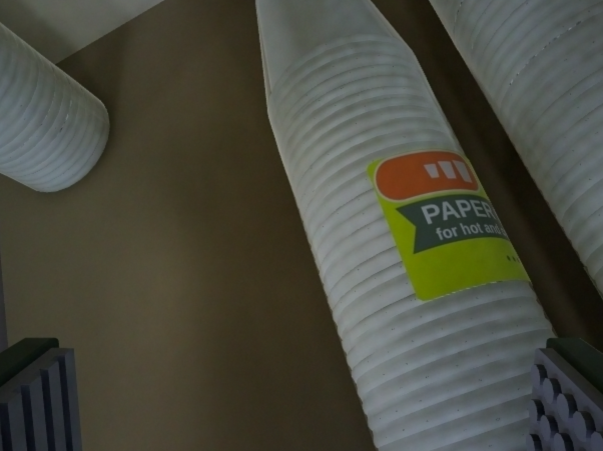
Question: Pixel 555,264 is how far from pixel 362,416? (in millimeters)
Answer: That's roughly 76 millimeters.

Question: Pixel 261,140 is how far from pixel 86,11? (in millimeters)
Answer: That's roughly 119 millimeters.

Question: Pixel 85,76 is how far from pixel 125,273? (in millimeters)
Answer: That's roughly 112 millimeters.

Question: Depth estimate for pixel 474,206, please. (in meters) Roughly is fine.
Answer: Maybe 0.13 meters.

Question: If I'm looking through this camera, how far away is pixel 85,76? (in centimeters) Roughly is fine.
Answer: Pixel 85,76 sits about 26 centimeters away.

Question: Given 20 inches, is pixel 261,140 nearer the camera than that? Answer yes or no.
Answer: Yes.

